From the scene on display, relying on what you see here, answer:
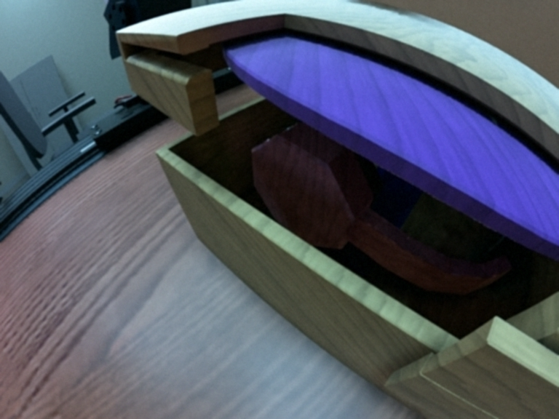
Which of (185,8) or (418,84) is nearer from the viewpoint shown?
(418,84)

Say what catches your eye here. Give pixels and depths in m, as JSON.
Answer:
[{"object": "headphones", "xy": [332, 181], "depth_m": 0.067}]

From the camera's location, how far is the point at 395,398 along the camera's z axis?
0.06 metres

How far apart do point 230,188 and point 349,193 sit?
0.07 m

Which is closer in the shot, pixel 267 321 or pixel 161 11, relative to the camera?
pixel 267 321

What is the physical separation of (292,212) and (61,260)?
15.9cm

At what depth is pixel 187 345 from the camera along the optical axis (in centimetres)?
8.6

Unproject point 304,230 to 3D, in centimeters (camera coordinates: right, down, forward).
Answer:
(0.9, 0.8, 9.3)

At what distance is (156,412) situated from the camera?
65 mm

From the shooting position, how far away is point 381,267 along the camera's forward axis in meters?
0.09

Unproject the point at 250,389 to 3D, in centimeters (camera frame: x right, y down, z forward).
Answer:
(-1.0, 6.4, 7.3)

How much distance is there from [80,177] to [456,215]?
0.30m

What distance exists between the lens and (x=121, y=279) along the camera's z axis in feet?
0.36

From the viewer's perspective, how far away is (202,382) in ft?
0.25

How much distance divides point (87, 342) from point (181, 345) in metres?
0.05

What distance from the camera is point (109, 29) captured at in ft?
0.54

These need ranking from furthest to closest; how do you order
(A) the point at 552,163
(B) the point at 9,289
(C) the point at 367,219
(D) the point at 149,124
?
1. (D) the point at 149,124
2. (B) the point at 9,289
3. (C) the point at 367,219
4. (A) the point at 552,163

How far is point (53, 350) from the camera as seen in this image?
7.8 cm
